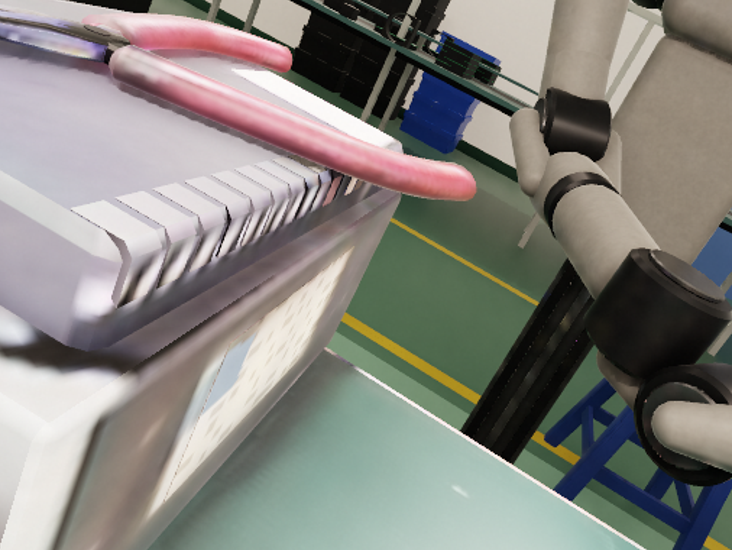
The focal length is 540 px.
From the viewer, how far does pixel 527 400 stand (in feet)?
2.875

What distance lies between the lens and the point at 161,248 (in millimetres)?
86

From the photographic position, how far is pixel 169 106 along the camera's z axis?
136 mm

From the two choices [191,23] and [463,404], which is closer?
[191,23]

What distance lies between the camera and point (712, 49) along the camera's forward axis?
0.540 meters

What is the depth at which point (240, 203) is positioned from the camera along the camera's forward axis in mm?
107

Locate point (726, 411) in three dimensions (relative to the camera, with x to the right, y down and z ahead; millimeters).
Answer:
(170, 64, 246)

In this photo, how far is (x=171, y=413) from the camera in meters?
0.110

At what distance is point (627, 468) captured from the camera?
1.788 m

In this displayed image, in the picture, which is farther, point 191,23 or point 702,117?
point 702,117

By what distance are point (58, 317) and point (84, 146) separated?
0.032m

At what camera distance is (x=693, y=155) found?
0.574 metres

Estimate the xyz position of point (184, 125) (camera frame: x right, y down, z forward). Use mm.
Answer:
(-42, -35, 129)

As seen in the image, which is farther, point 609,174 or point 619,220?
point 609,174

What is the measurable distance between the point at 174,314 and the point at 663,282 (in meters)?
0.257

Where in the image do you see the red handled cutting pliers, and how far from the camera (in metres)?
(408,174), 0.146 metres

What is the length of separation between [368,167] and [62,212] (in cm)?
7.6
